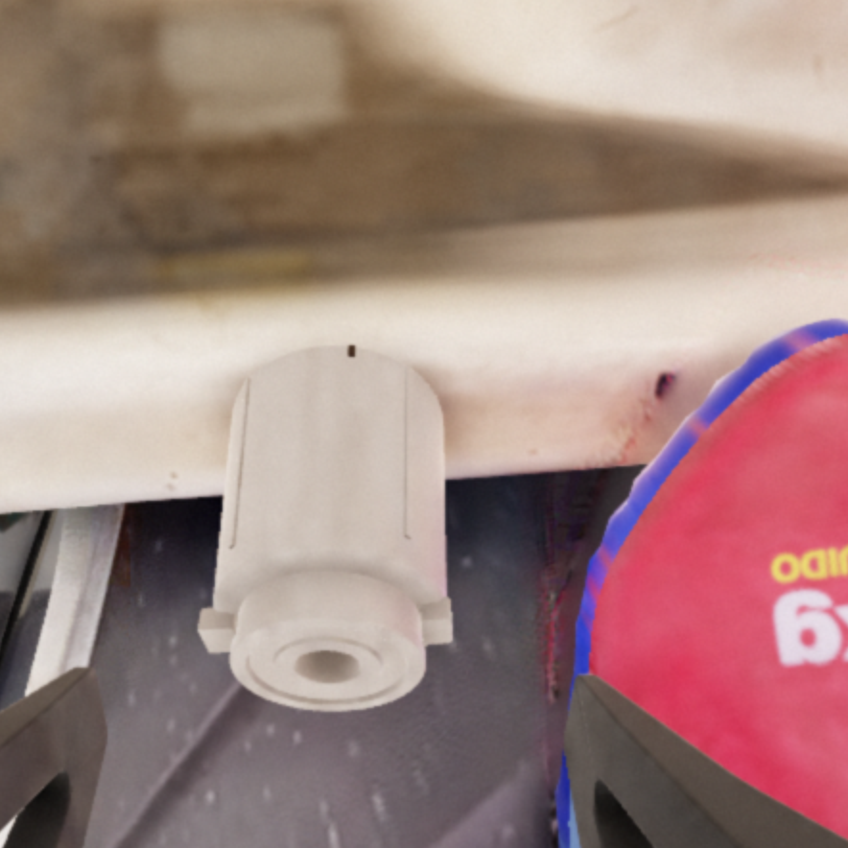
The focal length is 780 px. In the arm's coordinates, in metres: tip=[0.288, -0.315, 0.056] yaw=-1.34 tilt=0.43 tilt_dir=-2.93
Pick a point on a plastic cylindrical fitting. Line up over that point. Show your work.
Plastic cylindrical fitting: pixel (352, 517)
Where the gripper would land: (340, 561)
Gap right in the image ≈ 0.001 m
Gap up in the image ≈ 0.002 m
Image right, in the arm's axes = (cos(yaw), sin(yaw)) = (cos(-1.34), sin(-1.34)) = (0.229, -0.973)
Image up, in the arm's axes = (-sin(yaw), cos(yaw)) = (0.973, 0.229)
Move = gap right × image right + gap up × image up = 0.001 × (0.229, -0.973) + 0.002 × (0.973, 0.229) = (0.002, -0.001) m
New position = tip + move = (0.288, -0.315) + (0.002, -0.001) = (0.290, -0.316) m
Length of the move = √(0.002² + (-0.001)²) = 0.002 m
Lined up before the move (within 0.02 m)? 0.002 < 0.02, so yes
